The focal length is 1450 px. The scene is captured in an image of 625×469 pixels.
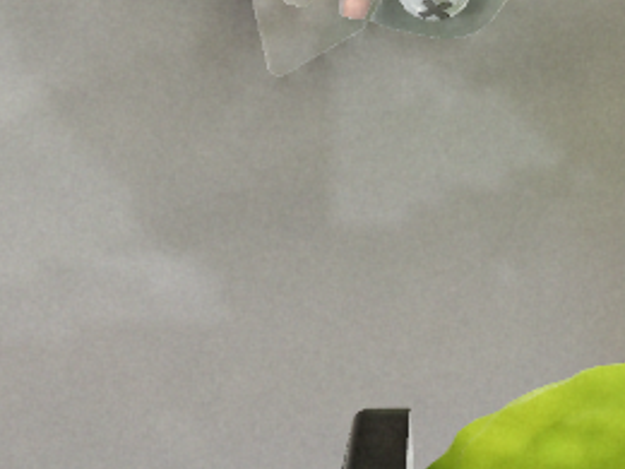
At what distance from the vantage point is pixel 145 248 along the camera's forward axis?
0.207m

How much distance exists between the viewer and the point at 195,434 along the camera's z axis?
0.902 ft

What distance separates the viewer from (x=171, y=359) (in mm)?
243

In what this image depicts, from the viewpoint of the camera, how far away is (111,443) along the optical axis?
11.00 inches

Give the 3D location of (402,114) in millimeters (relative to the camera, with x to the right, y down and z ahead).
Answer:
(11, -15, 175)

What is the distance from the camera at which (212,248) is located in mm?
207

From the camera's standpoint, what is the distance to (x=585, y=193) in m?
0.193

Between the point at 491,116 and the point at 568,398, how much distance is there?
4.5 centimetres

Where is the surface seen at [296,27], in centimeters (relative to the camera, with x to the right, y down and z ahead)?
(-0.2, -2.1, 15.0)

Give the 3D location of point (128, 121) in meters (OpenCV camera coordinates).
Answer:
(-0.022, -0.014, 0.177)

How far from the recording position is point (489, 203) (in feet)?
0.640

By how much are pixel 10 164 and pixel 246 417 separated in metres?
0.095

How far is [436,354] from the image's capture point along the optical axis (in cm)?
24.2

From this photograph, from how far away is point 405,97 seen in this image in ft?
0.564
